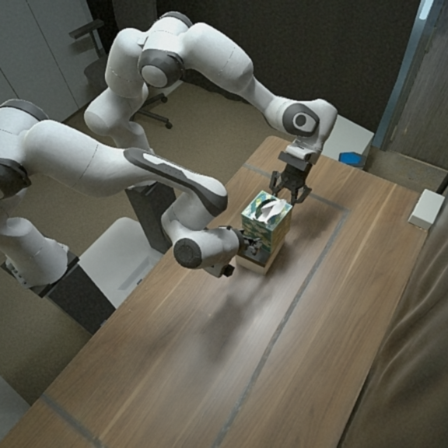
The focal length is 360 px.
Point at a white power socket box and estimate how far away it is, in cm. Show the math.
Location: (427, 211)
Edges: (416, 204), (436, 214)
Apparent span = √((436 - 416)² + (214 - 204)²) = 22 px
Real span ≈ 7.4 cm
Distance = focal length × real span / apparent span = 360 × 7.4 / 22 = 121.1 cm
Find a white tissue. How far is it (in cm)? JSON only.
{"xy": [278, 204], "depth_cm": 101.5}
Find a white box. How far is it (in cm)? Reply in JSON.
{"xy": [239, 261], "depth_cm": 119.8}
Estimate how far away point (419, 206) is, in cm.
125.7
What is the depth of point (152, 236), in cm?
174.7
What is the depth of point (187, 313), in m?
1.125
